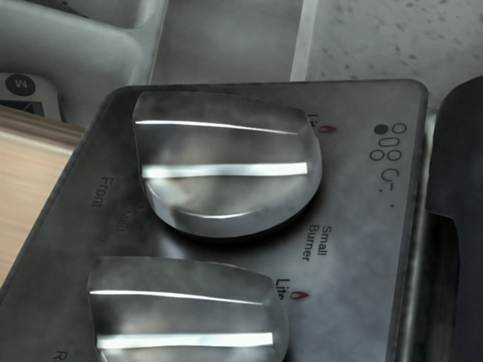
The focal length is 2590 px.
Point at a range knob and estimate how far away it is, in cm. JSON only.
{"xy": [223, 186], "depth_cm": 77.0}
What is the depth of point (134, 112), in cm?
76.6
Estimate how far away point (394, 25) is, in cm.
88.3
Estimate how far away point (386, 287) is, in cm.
75.5
